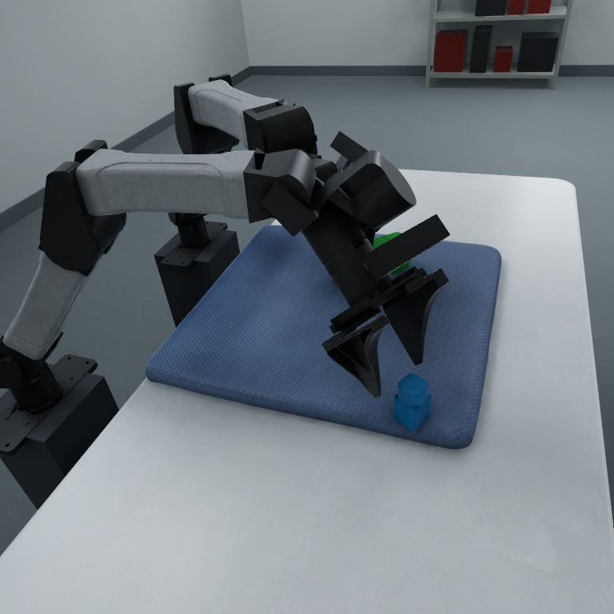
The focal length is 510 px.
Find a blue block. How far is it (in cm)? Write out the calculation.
Pixel: (408, 410)
Endpoints: (410, 429), (414, 374)
Size in pixels = sqrt((414 - 410)**2 + (429 - 374)**2) = 55 px
True size ~ 6.7 cm
Depth = focal length * true size / size in pixels = 510 * 6.7 / 55 = 62.1 cm
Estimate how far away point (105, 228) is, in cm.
59.6
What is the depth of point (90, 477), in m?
0.614
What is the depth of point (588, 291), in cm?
202.2
